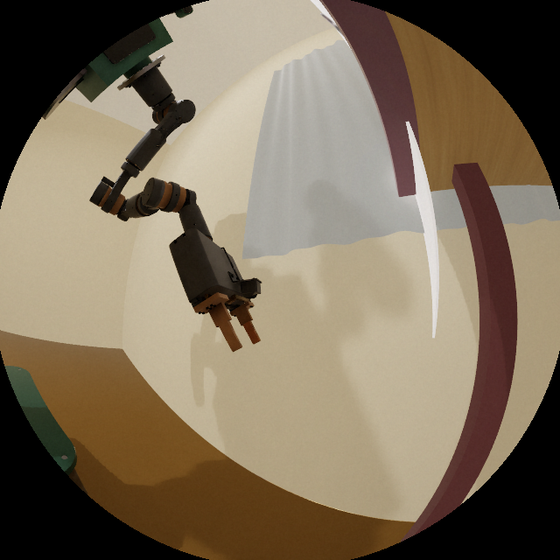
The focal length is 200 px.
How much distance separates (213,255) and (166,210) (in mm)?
149

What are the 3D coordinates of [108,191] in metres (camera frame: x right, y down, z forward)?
(-0.469, -0.243, 0.363)

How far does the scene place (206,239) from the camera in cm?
26.0

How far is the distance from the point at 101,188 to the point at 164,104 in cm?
32.4

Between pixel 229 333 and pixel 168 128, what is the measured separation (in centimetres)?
61.3

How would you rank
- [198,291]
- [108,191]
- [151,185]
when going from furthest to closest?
[108,191], [151,185], [198,291]

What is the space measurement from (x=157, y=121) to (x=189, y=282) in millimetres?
670

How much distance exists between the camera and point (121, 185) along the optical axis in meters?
0.387

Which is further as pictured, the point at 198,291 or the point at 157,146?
the point at 157,146

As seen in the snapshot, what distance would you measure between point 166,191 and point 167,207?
0.101ft

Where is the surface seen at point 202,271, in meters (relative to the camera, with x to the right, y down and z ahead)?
(-0.090, -0.010, 0.218)

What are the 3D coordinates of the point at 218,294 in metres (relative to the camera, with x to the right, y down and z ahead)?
(-0.069, 0.016, 0.214)

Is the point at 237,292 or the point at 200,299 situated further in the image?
the point at 237,292

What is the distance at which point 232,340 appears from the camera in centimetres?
22.3

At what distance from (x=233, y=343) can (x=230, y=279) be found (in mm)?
94

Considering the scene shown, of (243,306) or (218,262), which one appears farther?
(243,306)

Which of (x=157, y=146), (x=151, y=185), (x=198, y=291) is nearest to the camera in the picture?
(x=198, y=291)

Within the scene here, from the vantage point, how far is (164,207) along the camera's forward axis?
0.293m

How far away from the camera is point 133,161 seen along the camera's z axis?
37.4 cm

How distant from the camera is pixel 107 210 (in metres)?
0.384

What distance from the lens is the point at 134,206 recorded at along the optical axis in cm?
33.9

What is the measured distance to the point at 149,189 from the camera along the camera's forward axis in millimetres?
258

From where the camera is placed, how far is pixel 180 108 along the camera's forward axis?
0.387 meters
